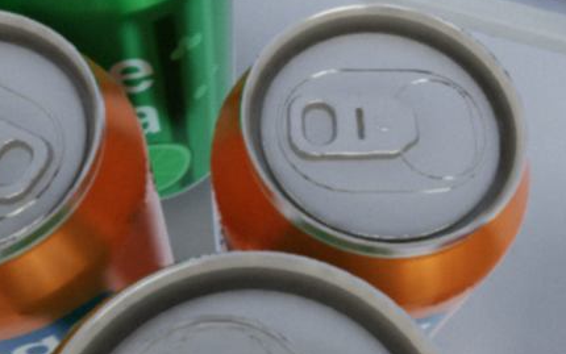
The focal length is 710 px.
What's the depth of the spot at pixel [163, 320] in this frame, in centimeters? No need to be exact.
Estimated at 9 centimeters.
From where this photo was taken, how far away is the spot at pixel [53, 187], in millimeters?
Around 127 millimeters.
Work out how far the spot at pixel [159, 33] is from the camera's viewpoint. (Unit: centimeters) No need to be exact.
17 centimeters, roughly.
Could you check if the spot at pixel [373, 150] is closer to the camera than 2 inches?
No.
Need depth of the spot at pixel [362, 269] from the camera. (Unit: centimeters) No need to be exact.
Somewhere near 13 centimeters.
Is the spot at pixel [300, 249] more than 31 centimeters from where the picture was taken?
No.
